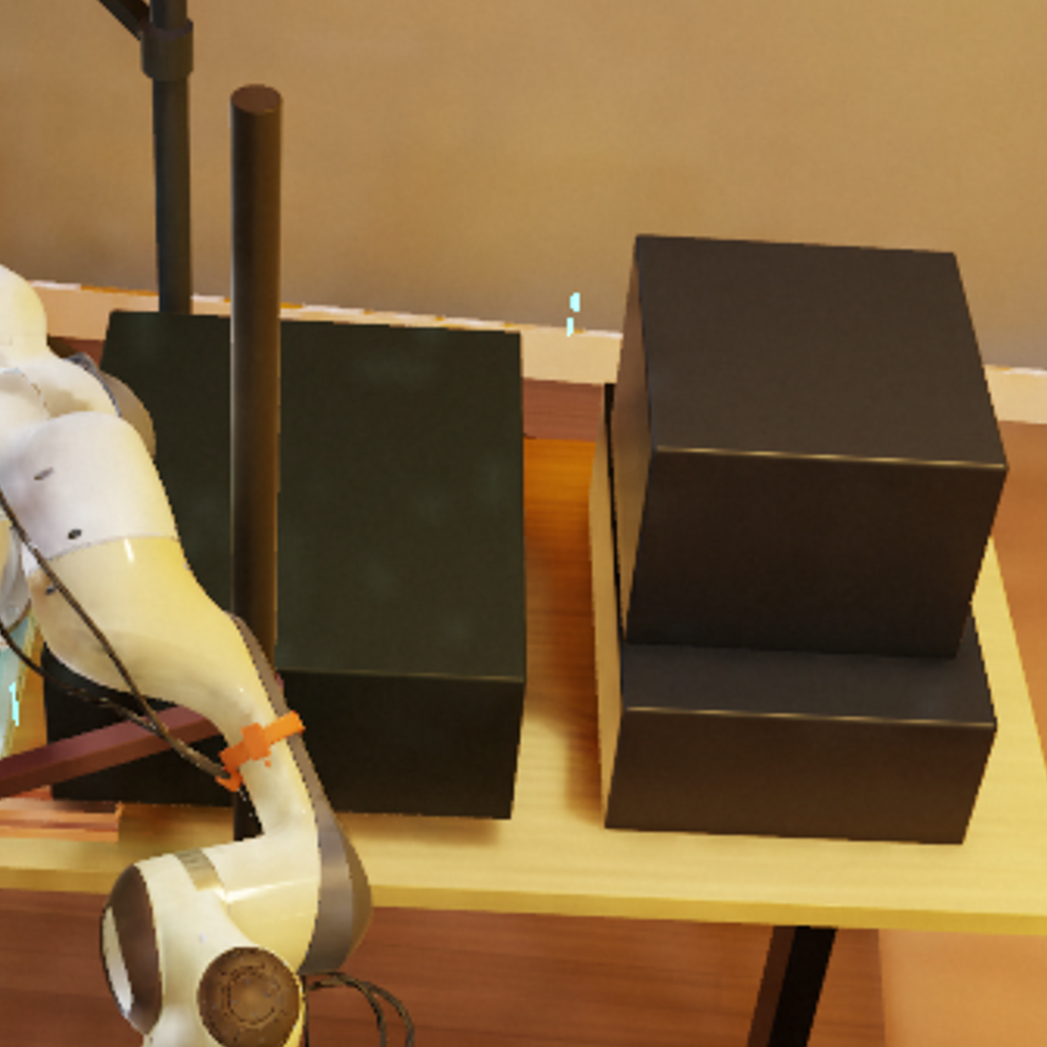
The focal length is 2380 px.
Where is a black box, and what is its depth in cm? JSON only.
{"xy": [764, 394], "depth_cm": 197.0}
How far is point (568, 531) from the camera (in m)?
2.394
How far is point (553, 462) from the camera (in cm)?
247.3
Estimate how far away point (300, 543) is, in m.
2.040
